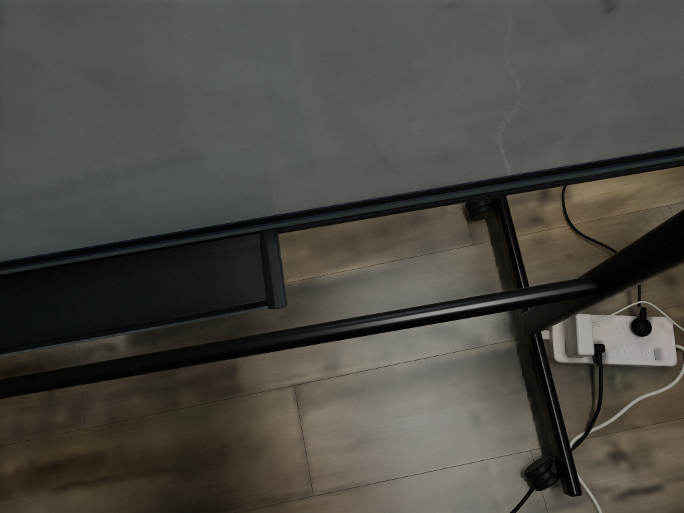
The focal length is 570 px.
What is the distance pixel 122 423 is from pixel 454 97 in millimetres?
1054

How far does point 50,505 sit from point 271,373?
0.466 m

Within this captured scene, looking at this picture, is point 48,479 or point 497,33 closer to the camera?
point 497,33

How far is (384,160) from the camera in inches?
9.69

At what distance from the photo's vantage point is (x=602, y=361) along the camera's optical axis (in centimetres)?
104.6

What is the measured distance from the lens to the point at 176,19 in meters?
0.144

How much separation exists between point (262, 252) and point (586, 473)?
0.958 metres

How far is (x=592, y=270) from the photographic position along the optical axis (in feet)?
2.294

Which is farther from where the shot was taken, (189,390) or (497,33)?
(189,390)

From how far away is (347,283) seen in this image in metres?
1.132

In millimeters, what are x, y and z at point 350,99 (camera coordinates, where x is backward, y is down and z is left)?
(-194, -54, -3)

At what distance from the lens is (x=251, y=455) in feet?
3.452

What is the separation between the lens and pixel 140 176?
0.223m

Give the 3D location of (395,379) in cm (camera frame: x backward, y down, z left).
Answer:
(-107.9, 23.5, -10.1)

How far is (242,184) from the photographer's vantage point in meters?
0.246

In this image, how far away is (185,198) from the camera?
0.250 meters

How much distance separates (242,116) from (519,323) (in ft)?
3.269

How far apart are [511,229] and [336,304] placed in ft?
1.187

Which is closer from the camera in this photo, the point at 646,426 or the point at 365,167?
the point at 365,167

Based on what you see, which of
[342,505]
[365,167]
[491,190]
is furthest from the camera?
[342,505]

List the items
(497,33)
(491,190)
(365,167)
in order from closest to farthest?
(497,33)
(365,167)
(491,190)

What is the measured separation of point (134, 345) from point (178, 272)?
89.7 centimetres

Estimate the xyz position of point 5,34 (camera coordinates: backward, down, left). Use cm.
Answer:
(-14.0, -5.5, 8.3)
